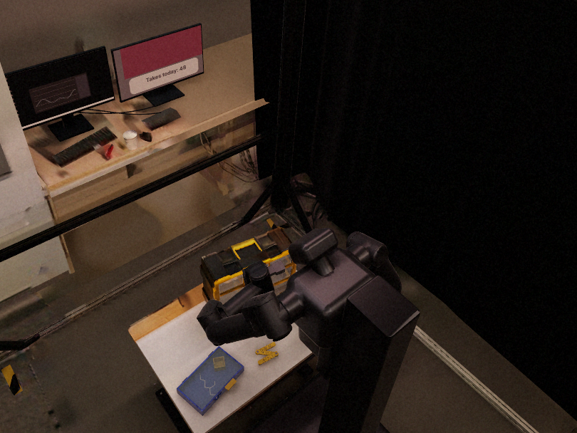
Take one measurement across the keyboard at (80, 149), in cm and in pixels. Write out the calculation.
Real size ~ 37.0 cm
Edges: (56, 163), (112, 131)
Apparent size = sqrt((112 - 56)**2 + (163 - 131)**2) = 64 px
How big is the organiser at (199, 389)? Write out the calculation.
Real size ~ 24.9 cm
Edges: (188, 402), (233, 357)
Apparent size = sqrt((233 - 188)**2 + (402 - 357)**2) = 64 px
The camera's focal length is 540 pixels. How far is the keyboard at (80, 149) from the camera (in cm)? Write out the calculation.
Distance from the camera = focal length * real size / apparent size = 540 * 37.0 / 64 = 312.2 cm
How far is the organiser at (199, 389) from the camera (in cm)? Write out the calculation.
Distance from the camera = focal length * real size / apparent size = 540 * 24.9 / 64 = 210.1 cm
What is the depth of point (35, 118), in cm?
300.9
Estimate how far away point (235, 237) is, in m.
3.627
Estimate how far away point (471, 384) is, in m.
2.892
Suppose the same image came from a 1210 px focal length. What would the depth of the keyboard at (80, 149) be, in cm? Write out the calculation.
Distance from the camera = focal length * real size / apparent size = 1210 * 37.0 / 64 = 699.5 cm
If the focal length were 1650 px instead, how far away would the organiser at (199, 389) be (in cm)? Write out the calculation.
Distance from the camera = focal length * real size / apparent size = 1650 * 24.9 / 64 = 642.0 cm
